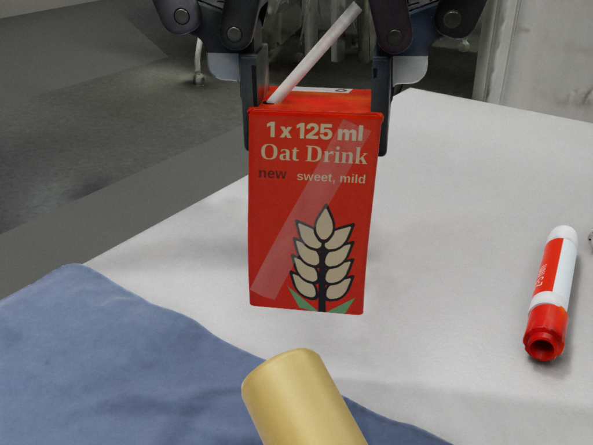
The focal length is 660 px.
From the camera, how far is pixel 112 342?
0.321 meters

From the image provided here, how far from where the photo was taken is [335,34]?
234 mm

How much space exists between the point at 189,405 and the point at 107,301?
0.308ft

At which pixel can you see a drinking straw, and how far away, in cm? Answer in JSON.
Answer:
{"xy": [335, 32], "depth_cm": 23.3}

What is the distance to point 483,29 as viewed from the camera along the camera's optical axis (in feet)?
3.822

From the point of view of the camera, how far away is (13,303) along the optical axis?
0.347 meters

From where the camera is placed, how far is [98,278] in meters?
0.370

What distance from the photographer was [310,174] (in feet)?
0.816

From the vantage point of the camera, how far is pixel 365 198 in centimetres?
25.0

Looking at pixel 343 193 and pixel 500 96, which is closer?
pixel 343 193

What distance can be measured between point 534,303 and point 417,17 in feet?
0.572

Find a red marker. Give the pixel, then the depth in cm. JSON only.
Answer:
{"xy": [564, 247], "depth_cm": 38.0}

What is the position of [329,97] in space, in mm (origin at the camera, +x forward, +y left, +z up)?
(253, -13, 47)

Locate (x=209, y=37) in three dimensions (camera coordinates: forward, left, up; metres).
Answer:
(0.236, 0.031, 0.066)

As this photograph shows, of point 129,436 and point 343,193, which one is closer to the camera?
point 343,193

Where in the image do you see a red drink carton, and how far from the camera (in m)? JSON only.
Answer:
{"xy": [338, 158], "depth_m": 0.243}

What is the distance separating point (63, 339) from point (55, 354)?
0.011m

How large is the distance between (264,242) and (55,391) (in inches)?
4.60

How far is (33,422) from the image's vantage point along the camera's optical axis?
277 mm
